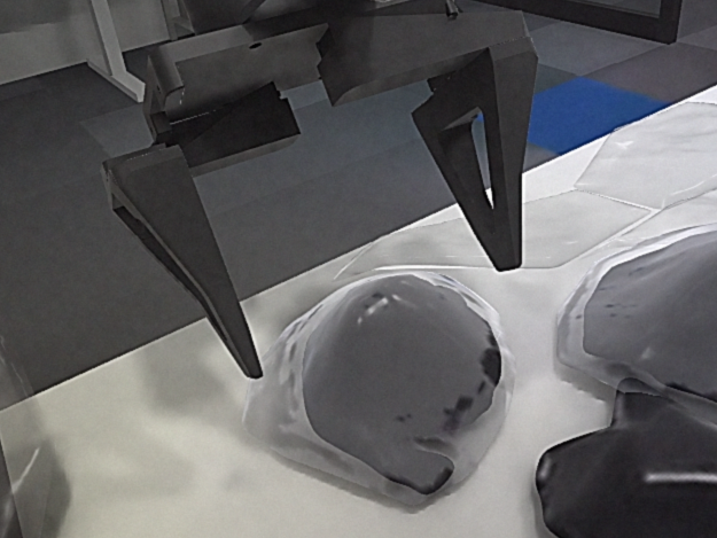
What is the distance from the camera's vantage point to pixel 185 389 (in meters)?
0.295

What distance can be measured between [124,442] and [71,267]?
165.5 cm

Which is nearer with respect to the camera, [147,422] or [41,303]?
[147,422]

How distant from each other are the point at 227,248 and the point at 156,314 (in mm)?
284

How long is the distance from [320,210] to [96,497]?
5.537 feet

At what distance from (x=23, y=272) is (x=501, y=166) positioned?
179.5cm

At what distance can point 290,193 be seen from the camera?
79.58 inches

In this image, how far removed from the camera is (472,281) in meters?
0.338

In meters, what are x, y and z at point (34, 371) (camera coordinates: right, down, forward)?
(-0.666, 0.210, 1.483)

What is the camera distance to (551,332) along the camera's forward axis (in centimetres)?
30.3

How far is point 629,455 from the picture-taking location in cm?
21.9

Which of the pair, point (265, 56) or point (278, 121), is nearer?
point (265, 56)

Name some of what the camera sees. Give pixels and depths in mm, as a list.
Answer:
- clear flat sheet [585, 216]: 358 mm

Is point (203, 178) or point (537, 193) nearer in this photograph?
point (537, 193)

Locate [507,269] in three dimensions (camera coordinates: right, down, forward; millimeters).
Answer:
(55, 0, 268)

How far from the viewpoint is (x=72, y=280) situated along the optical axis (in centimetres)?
175.4

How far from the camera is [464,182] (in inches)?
10.97

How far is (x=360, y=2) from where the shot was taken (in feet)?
0.736
